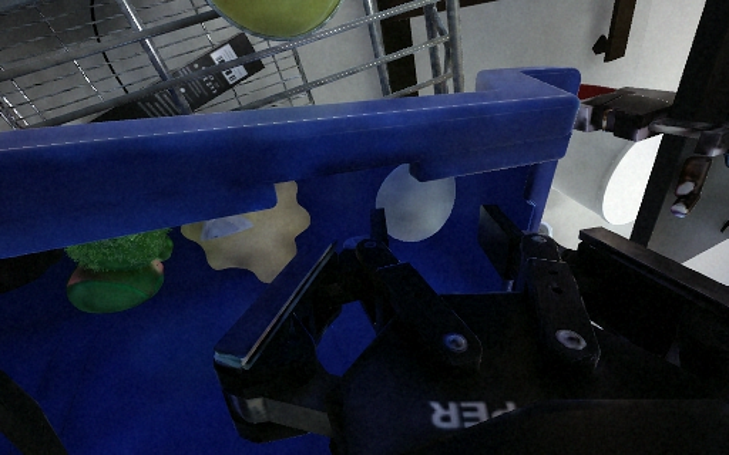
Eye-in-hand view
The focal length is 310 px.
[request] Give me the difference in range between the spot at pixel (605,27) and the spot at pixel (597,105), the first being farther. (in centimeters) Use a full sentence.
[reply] Taking the spot at pixel (597,105) as the reference, the spot at pixel (605,27) is farther away by 79.2 cm.
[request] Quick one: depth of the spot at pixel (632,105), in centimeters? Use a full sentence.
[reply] The estimated depth of the spot at pixel (632,105) from the camera is 24.7 cm.
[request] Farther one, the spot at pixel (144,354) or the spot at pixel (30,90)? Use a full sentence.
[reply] Depth comparison of the spot at pixel (144,354) and the spot at pixel (30,90): the farther is the spot at pixel (30,90).
